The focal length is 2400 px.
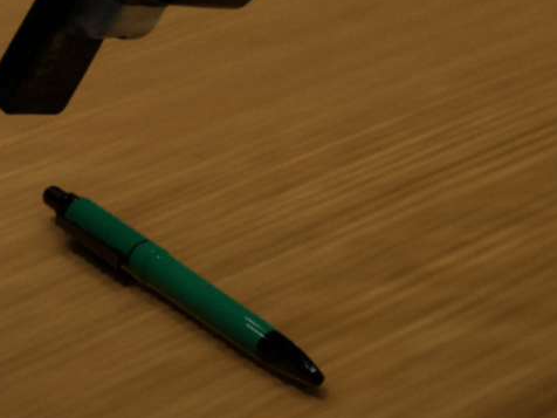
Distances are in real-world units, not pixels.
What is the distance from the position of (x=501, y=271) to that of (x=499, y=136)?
0.101 meters

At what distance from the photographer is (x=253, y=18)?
0.895 meters

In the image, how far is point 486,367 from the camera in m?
0.646

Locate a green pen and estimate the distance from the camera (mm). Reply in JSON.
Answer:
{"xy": [117, 245], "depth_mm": 693}

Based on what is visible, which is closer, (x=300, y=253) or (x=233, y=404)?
(x=233, y=404)

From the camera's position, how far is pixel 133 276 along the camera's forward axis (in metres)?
0.691

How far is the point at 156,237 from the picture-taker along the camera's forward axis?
0.720 metres

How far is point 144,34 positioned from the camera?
0.521m

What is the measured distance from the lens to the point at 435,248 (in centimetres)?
71.3

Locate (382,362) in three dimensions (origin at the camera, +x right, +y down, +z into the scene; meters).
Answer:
(0.028, 0.041, 0.648)

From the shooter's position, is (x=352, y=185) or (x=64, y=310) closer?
(x=64, y=310)

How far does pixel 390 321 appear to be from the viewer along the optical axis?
0.670 metres

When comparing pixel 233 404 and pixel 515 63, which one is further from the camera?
pixel 515 63

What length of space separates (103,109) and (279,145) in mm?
68

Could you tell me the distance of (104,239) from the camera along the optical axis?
2.291 ft

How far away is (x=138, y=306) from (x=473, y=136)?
16.2 centimetres

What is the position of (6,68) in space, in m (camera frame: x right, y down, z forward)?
(-0.059, -0.031, 0.521)

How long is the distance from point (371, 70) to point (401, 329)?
0.650 ft
